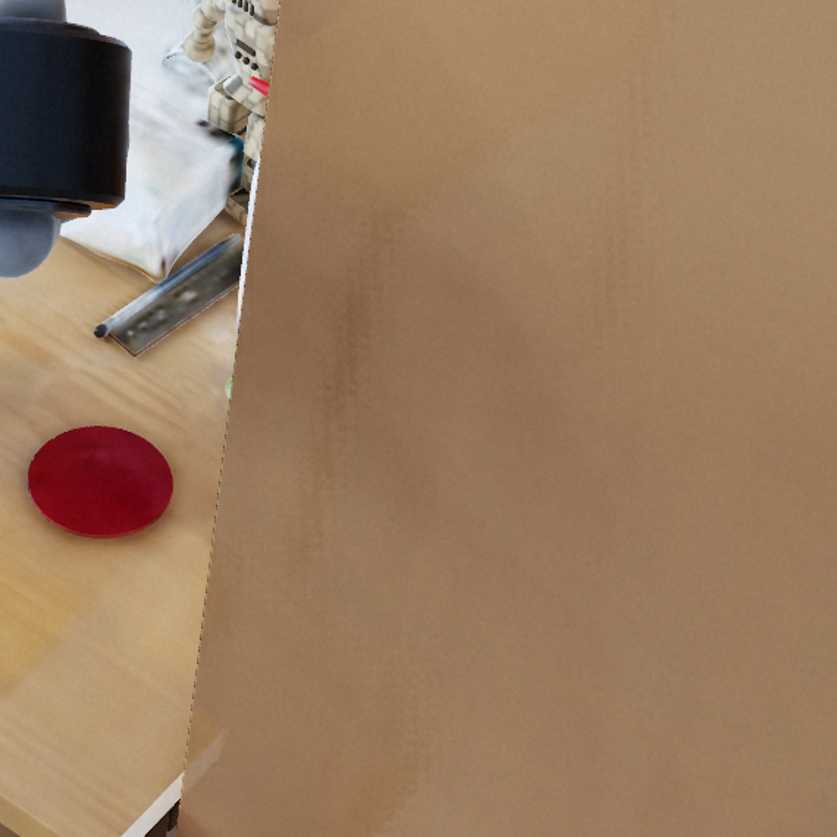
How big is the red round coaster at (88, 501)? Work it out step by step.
True span ≈ 8.4 cm
Edges: (28, 482), (172, 482)
Span in pixels = 172 - 28 = 144 px
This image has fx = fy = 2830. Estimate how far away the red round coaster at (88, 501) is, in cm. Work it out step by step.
Depth = focal length × true span / span in pixels = 2830 × 8.4 / 144 = 165.1 cm
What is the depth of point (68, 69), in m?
1.032
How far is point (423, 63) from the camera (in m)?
1.091
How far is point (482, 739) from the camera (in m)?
1.311
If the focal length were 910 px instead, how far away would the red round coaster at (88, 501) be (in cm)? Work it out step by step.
Depth = focal length × true span / span in pixels = 910 × 8.4 / 144 = 53.1 cm
